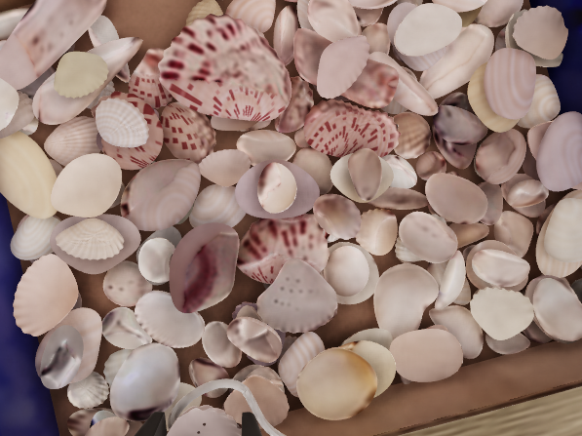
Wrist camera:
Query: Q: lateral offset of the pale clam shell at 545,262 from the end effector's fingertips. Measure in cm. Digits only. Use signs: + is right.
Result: 14
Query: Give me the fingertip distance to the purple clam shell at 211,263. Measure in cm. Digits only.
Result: 7
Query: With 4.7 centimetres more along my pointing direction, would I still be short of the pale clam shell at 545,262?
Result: yes
